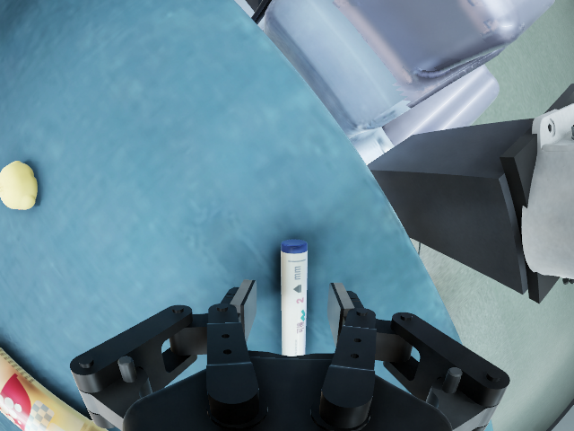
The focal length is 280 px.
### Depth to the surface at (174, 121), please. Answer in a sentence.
The distance from the camera to the surface at (174, 121) is 14.6 centimetres.

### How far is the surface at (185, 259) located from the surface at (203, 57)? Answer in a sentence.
In the real scene, the surface at (185, 259) and the surface at (203, 57) are separated by 12.4 centimetres, point to point.

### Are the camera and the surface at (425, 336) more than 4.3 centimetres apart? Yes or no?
yes

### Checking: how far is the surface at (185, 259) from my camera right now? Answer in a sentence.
The depth at the surface at (185, 259) is 16.1 centimetres.

